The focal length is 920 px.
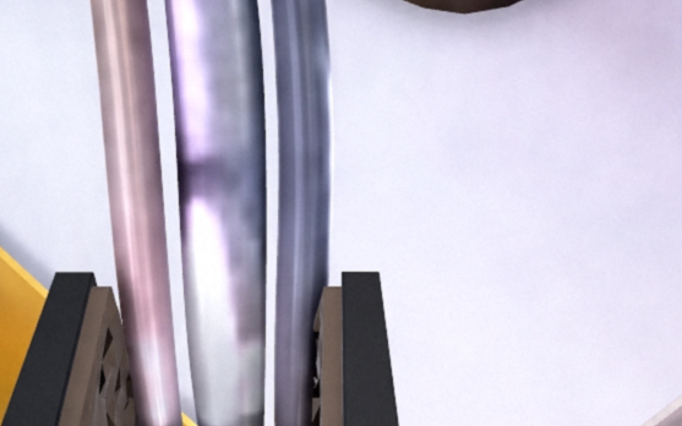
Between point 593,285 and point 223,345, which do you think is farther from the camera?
point 593,285

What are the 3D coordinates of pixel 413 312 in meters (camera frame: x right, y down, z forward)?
(0.016, 0.023, 0.210)

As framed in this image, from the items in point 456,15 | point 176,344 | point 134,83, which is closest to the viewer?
point 134,83

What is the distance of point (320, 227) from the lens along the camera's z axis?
10.1 cm

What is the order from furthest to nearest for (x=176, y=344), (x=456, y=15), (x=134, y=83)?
(x=176, y=344) > (x=456, y=15) > (x=134, y=83)

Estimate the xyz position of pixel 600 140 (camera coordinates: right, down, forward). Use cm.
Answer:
(5.6, -1.6, 19.9)

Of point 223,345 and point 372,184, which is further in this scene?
point 372,184

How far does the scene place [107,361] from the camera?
97 millimetres

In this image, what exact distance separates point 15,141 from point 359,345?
0.13m

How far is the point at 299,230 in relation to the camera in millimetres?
101

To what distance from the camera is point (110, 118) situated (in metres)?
0.10

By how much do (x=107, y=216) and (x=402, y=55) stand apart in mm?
73

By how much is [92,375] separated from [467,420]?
142 mm

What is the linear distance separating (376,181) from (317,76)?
0.347ft

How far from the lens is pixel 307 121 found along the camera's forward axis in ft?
0.32

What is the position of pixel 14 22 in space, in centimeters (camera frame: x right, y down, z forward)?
(-6.7, -3.9, 19.1)

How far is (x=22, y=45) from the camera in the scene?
19.2 centimetres

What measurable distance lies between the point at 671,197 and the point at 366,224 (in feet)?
0.22

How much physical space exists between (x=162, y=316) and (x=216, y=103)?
25mm

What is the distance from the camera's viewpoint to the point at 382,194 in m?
0.20

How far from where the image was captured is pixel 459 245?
206 millimetres

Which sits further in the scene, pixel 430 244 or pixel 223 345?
pixel 430 244

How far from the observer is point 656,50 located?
7.63 inches
